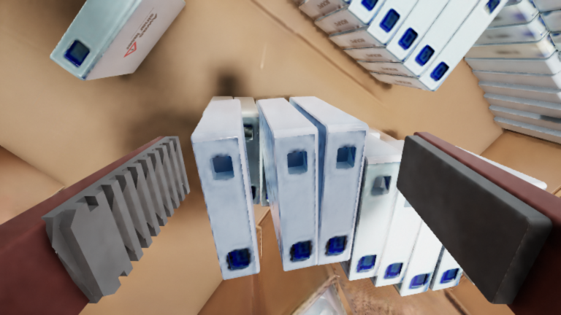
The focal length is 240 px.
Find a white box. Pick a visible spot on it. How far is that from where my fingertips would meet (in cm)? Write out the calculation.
Where the fingertips would meet: pixel (290, 163), depth ~ 7.6 cm
White box: pixel (231, 210), depth ~ 11.3 cm
Forward = object depth - fingertip depth = 11.3 - 7.6 = 3.7 cm
Right of the fingertips ~ -2.7 cm
Down from the fingertips ~ 2.4 cm
Straight-line distance = sqrt(forward**2 + right**2 + down**2) = sqrt(3.7**2 + (-2.7)**2 + 2.4**2) = 5.2 cm
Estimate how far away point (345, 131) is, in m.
0.11
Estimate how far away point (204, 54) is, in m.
0.24
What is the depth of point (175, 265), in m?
0.34
